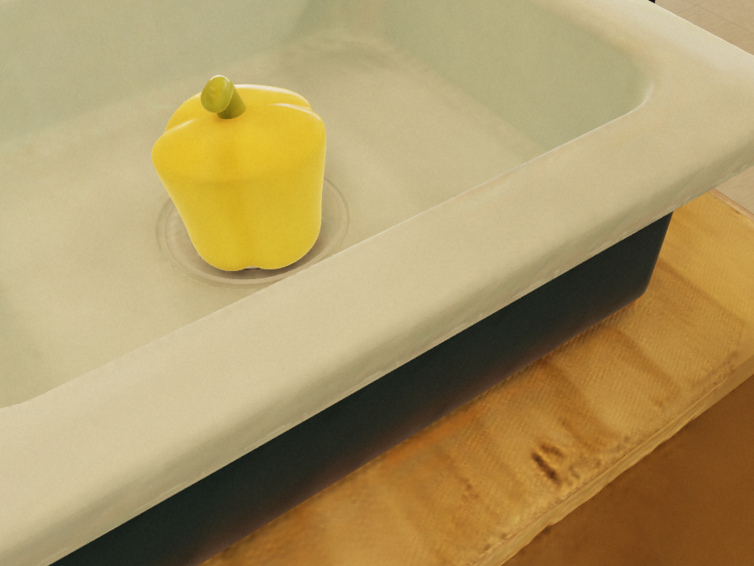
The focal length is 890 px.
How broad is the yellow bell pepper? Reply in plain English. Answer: My estimate is 4.8 centimeters.
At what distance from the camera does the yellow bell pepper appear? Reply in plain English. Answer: Its depth is about 24.9 centimeters.
